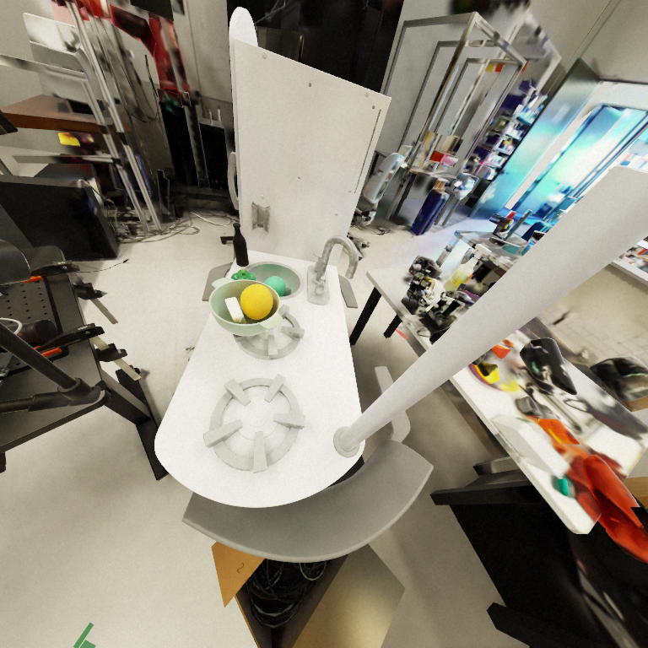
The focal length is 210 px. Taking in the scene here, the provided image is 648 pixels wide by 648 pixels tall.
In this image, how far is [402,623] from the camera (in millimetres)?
780

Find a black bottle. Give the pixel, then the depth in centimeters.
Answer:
[241, 248], 51.6 centimeters

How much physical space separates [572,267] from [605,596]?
1197 millimetres

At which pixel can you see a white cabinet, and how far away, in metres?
(239, 24), 0.358 metres

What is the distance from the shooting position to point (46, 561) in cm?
70.3

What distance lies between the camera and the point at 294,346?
0.412 m

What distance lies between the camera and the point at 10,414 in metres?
0.365

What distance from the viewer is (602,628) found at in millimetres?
615

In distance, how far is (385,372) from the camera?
71.7 centimetres

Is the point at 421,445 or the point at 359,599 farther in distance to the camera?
the point at 421,445

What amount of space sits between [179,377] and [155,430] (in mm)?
312

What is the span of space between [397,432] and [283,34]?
1868 millimetres

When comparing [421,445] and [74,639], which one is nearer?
[74,639]

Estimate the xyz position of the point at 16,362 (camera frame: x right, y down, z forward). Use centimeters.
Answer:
(-60.4, 7.5, 40.7)

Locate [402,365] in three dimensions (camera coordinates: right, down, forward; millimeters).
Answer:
(604, 320, 1586)

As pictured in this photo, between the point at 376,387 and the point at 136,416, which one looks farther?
the point at 376,387

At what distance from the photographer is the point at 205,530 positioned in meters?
0.296

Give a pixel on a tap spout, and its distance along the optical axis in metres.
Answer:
(349,247), 0.443 metres

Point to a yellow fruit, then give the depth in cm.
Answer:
[251,305], 36.6 cm

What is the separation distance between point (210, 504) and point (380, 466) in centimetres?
34.7

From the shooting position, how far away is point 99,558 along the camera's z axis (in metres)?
0.729
